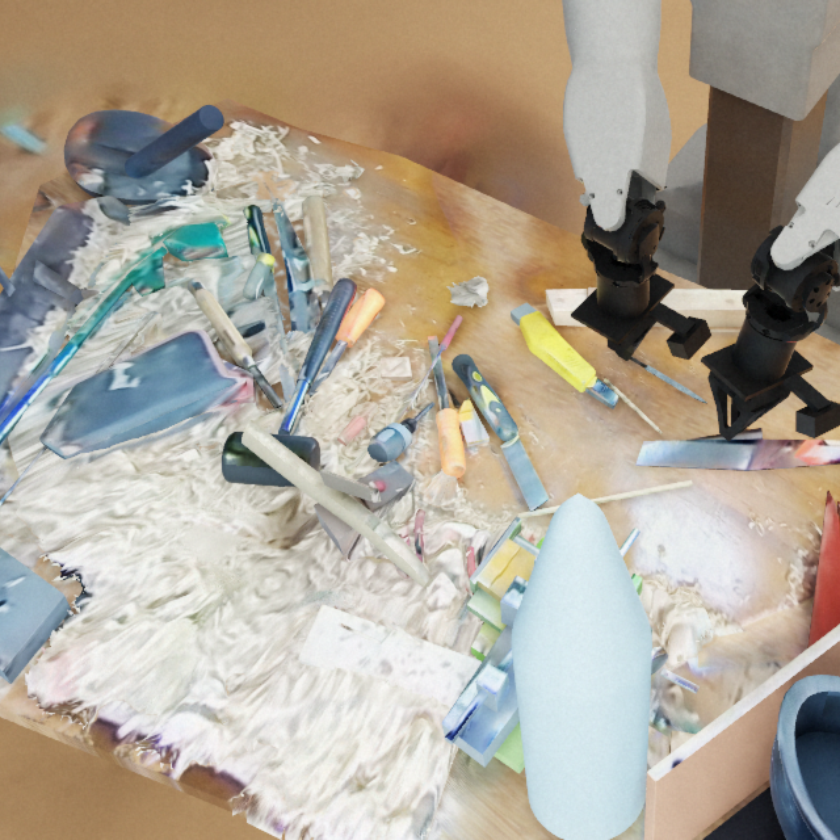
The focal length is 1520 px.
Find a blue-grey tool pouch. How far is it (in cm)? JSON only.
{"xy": [183, 361], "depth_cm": 171.3}
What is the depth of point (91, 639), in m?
1.539
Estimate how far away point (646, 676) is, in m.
1.191
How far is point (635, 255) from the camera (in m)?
1.558
